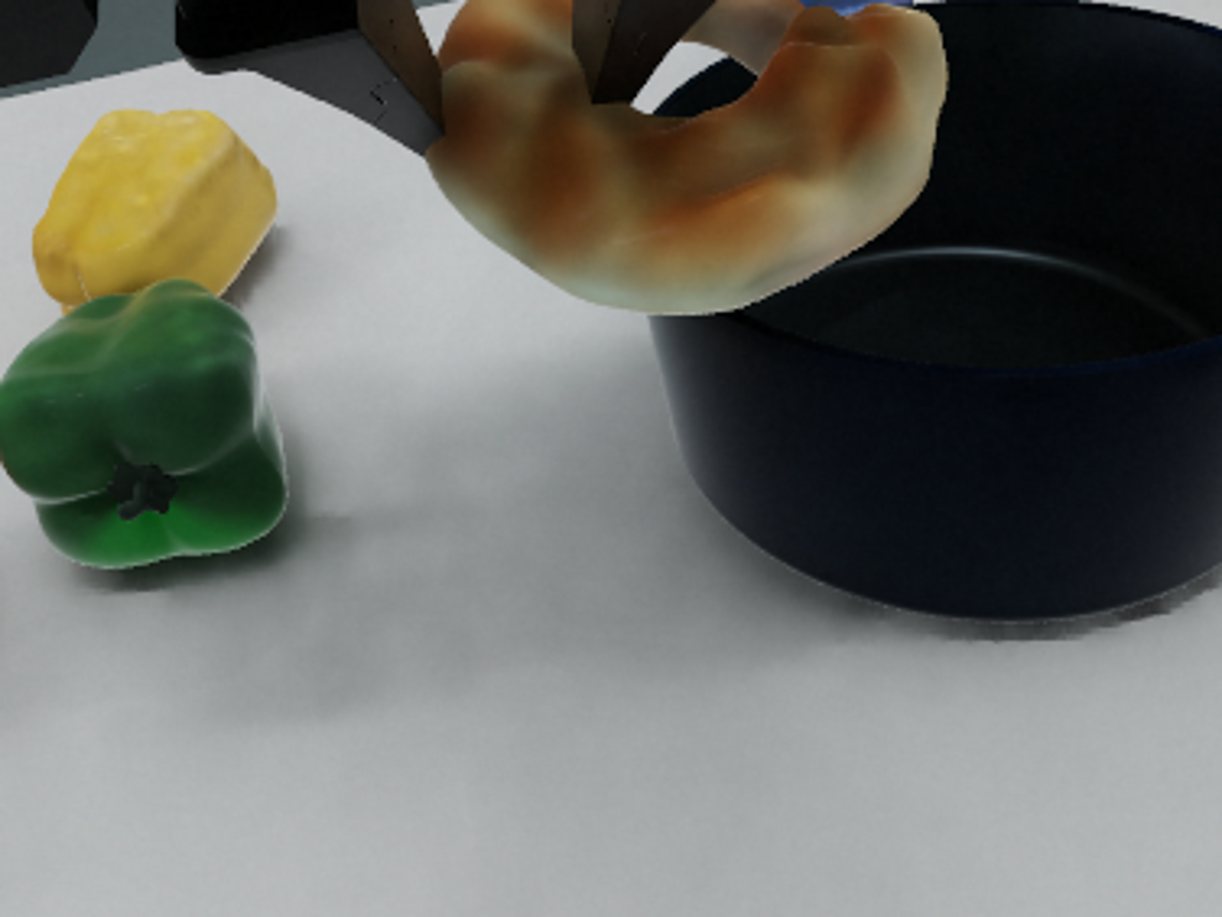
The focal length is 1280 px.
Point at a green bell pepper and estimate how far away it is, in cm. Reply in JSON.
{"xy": [134, 424], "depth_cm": 32.6}
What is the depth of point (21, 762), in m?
0.323
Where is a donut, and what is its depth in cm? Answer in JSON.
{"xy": [827, 183], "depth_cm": 22.0}
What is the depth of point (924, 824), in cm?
26.7
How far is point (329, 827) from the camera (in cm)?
29.2
